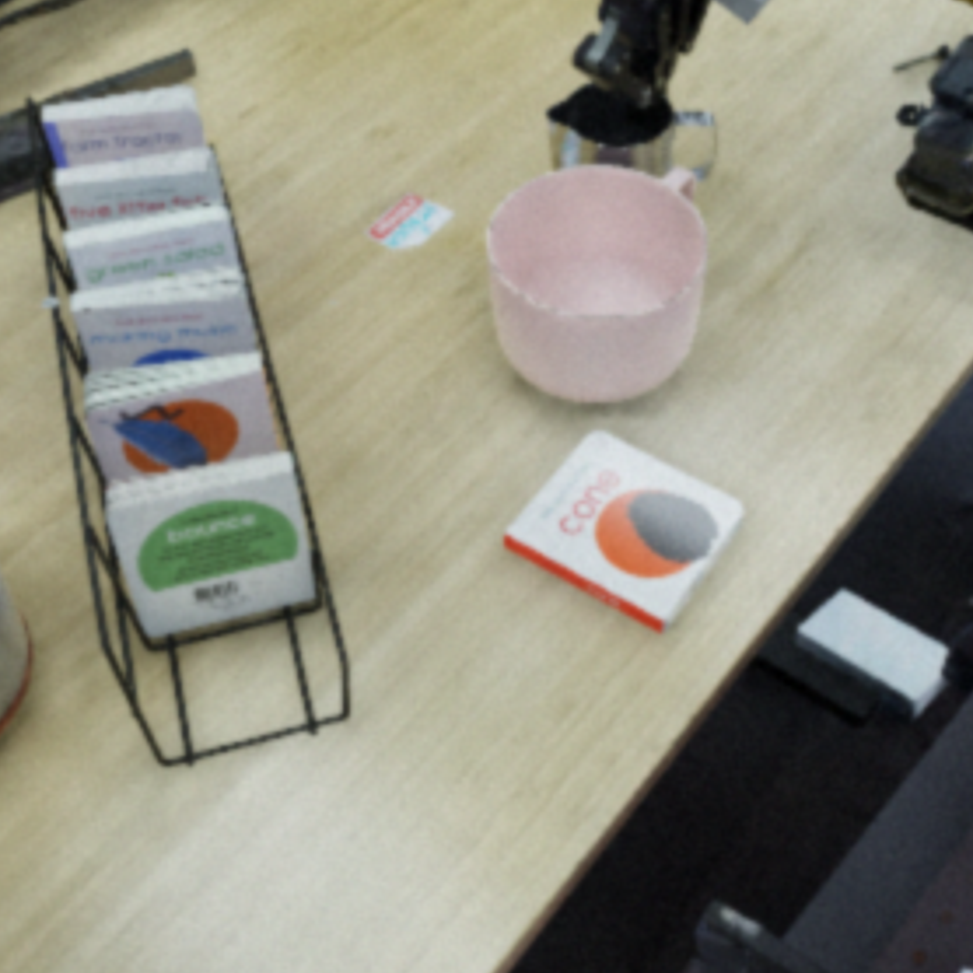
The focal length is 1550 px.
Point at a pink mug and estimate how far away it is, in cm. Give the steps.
Pixel: (572, 257)
Endpoints: (596, 165), (596, 402)
Size in pixels = 402 - 165 = 237 px
Physical size ≈ 14.4 cm
Distance = focal length * physical size / size in pixels = 1550 * 14.4 / 237 = 94.2 cm
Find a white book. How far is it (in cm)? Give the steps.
Pixel: (211, 554)
Endpoints: (119, 561), (304, 526)
Size in pixels = sqrt((304 - 119)^2 + (561 - 526)^2) = 188 px
Physical size ≈ 8.9 cm
Distance = focal length * physical size / size in pixels = 1550 * 8.9 / 188 = 73.4 cm
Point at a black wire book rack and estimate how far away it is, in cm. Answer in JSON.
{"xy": [117, 586], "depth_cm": 73.8}
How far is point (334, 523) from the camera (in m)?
0.84
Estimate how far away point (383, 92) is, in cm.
110.1
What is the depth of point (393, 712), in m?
0.77
